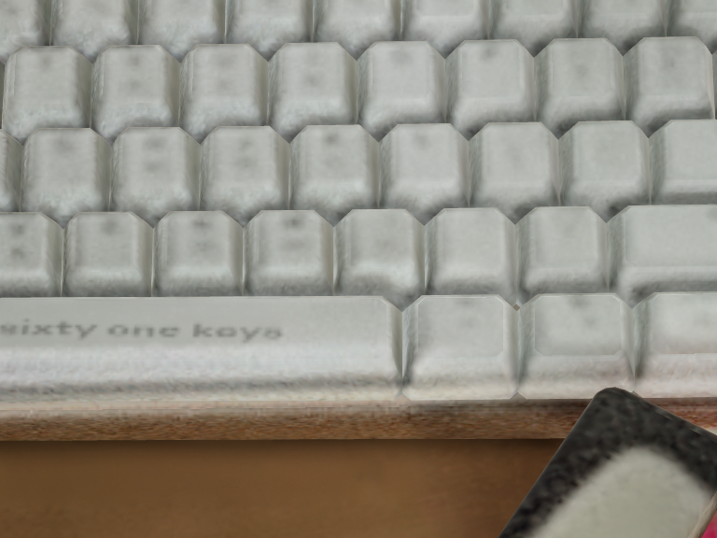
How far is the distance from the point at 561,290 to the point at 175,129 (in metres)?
0.089

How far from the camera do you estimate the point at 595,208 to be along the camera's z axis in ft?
1.996

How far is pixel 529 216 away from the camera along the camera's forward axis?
1.976ft

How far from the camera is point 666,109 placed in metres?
0.613

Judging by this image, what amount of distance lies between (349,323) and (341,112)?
0.162 ft

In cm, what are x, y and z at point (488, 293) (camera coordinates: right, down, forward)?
(2.7, 0.5, 60.1)

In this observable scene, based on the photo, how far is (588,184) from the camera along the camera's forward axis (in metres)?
0.605

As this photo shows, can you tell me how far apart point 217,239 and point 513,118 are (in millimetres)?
69

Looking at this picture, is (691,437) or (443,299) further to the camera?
(443,299)

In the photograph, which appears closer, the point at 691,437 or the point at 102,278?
the point at 691,437

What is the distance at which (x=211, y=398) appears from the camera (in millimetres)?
599

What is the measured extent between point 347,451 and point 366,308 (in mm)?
34

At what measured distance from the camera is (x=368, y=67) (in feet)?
2.022

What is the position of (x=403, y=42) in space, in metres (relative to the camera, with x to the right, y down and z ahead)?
(0.010, -0.049, 0.618)

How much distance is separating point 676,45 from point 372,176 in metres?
0.071

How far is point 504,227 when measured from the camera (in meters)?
0.602

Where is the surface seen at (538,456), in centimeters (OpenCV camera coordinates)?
(3.8, 4.0, 60.9)

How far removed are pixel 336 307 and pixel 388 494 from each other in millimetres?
42

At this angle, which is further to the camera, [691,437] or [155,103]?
[155,103]

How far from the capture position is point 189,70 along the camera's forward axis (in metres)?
0.617

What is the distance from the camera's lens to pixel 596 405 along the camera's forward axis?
1.310 ft
